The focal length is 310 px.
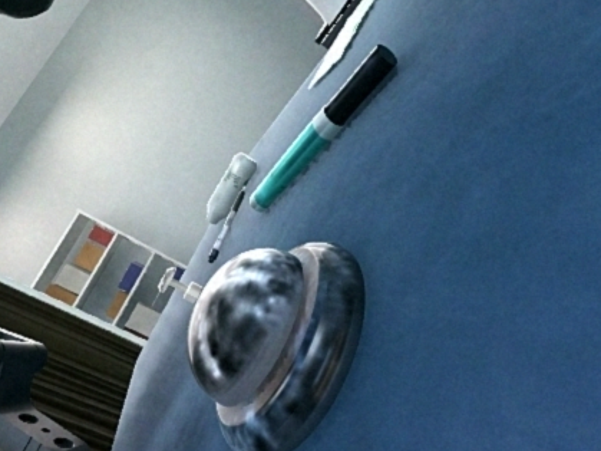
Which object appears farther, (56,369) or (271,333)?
(56,369)

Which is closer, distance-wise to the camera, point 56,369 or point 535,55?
point 535,55

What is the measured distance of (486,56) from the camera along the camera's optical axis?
0.381 feet

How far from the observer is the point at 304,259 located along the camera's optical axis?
115 millimetres

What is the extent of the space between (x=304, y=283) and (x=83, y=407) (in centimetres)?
83.1

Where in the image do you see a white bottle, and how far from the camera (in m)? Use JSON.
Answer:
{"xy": [235, 175], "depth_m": 0.466}

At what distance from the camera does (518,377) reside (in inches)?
2.09

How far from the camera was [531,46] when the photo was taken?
0.10 m

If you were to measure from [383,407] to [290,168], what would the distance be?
7.17 inches

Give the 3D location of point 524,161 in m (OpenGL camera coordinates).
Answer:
(0.045, 0.012, -0.079)

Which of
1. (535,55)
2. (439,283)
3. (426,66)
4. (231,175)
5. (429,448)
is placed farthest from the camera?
(231,175)

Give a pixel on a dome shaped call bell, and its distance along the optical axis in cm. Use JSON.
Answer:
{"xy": [243, 341], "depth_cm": 8.4}

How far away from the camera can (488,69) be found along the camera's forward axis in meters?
0.11

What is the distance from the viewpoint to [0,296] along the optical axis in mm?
736

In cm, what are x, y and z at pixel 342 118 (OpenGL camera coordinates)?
(1.9, 6.1, -19.9)

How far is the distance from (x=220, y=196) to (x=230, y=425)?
16.17 inches

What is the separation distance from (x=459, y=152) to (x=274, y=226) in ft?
0.46

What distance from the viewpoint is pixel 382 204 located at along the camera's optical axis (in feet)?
0.38

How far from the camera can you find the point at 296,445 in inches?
3.09
